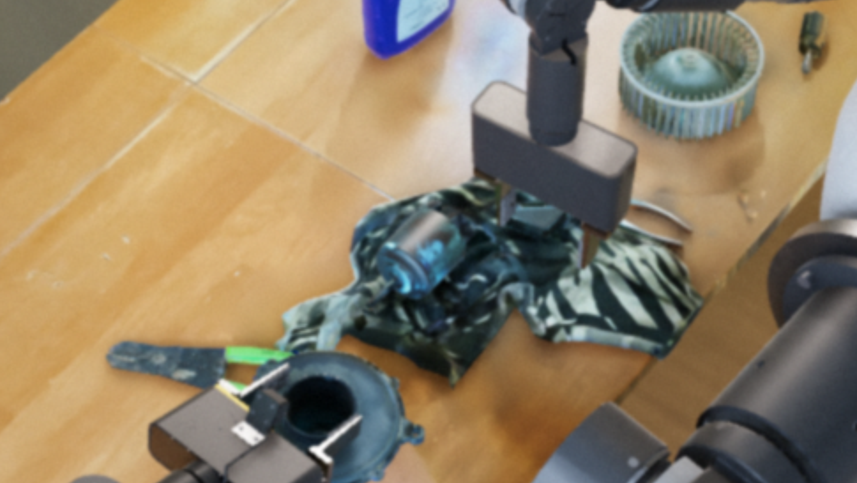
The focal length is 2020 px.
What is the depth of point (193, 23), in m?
2.309
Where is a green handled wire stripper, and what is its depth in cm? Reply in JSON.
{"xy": [205, 368], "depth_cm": 199.6}
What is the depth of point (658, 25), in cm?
218.5
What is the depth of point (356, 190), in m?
2.138
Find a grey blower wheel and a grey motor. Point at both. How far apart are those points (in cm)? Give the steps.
Grey blower wheel: pixel (682, 78), depth ≈ 214.4 cm
Grey motor: pixel (400, 259), depth ≈ 197.9 cm
Difference across the image ≈ 36.5 cm
Depth difference = 214.4 − 197.9 = 16.5 cm
Distance = √(difference across the image² + depth difference²) = √(36.5² + 16.5²) = 40.1 cm
